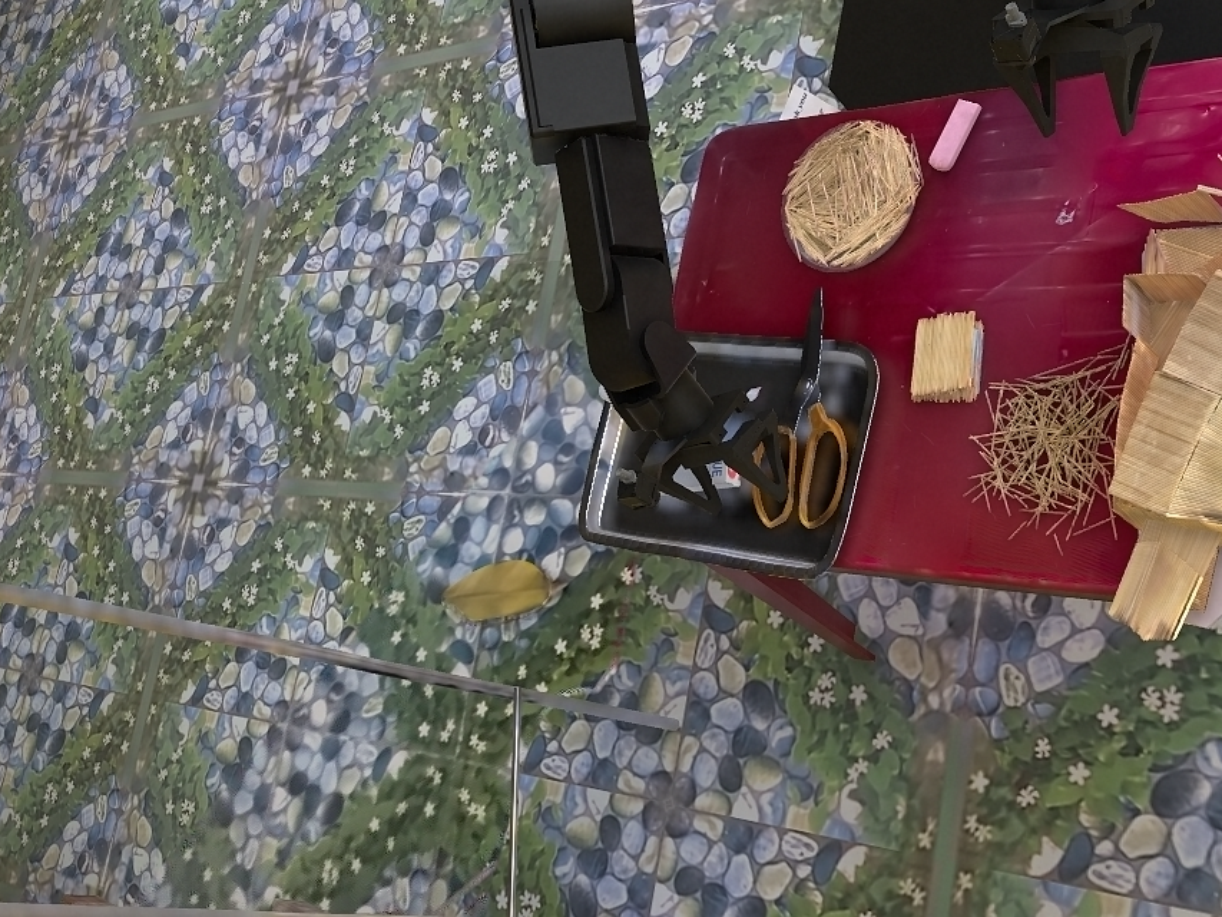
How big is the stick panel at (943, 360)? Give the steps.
Real span ~ 7.0 cm
Edges: (941, 392), (948, 315)
Span in the image = sqrt((948 - 941)**2 + (392 - 315)**2) = 77 px
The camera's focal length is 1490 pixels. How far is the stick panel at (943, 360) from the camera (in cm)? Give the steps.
Distance from the camera = focal length * real span / span in the image = 1490 * 7.0 / 77 = 135.5 cm
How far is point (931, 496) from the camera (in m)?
1.27
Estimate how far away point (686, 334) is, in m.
1.47
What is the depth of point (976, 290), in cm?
130.1
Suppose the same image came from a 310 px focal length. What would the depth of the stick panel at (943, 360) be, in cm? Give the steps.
Distance from the camera = focal length * real span / span in the image = 310 * 7.0 / 77 = 28.2 cm
